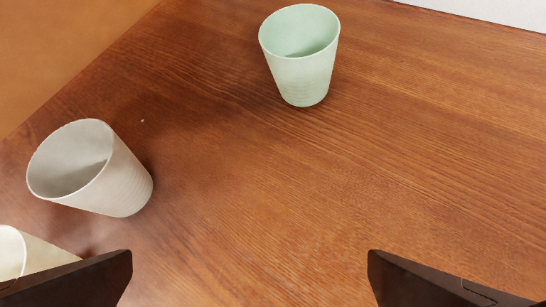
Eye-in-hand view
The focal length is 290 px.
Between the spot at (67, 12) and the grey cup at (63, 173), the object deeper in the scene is the spot at (67, 12).
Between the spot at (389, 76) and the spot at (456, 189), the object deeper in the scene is the spot at (389, 76).
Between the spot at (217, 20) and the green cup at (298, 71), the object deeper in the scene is the spot at (217, 20).
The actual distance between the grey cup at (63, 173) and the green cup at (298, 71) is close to 24 cm.
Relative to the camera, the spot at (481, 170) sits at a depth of 26 cm.
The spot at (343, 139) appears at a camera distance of 30 cm.
